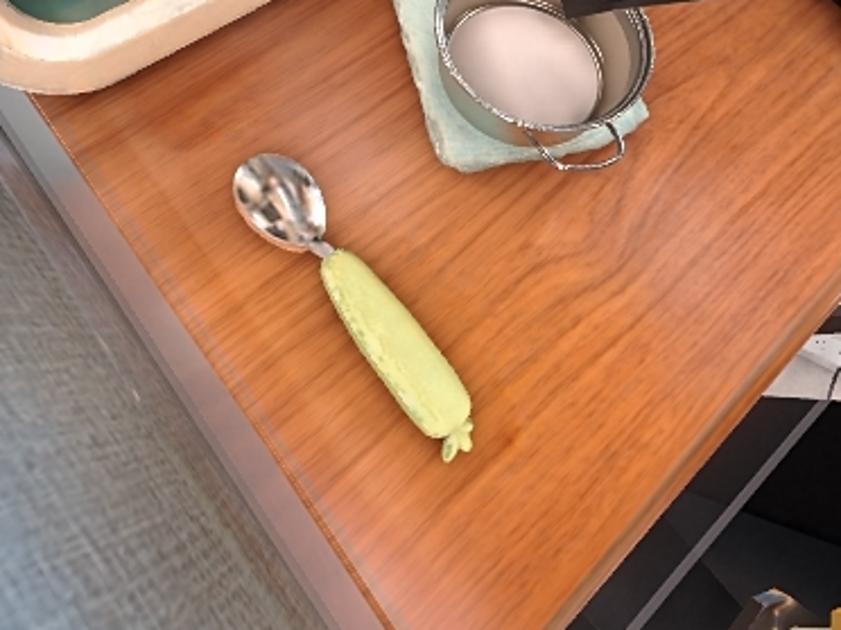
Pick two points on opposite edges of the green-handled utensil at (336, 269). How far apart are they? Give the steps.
Actual size ≈ 14.7 cm
Edge pixels: (246, 161), (470, 429)
Size in the image = √((470 - 246)² + (429 - 161)²) = 349 px
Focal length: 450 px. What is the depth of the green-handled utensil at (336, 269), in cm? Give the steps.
Distance = focal length × actual size / size in the image = 450 × 14.7 / 349 = 19.0 cm
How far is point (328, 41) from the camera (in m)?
0.227
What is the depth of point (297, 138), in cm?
21.2
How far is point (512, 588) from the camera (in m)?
0.173
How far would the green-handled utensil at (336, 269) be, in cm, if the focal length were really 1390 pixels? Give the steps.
Distance = focal length × actual size / size in the image = 1390 × 14.7 / 349 = 58.5 cm
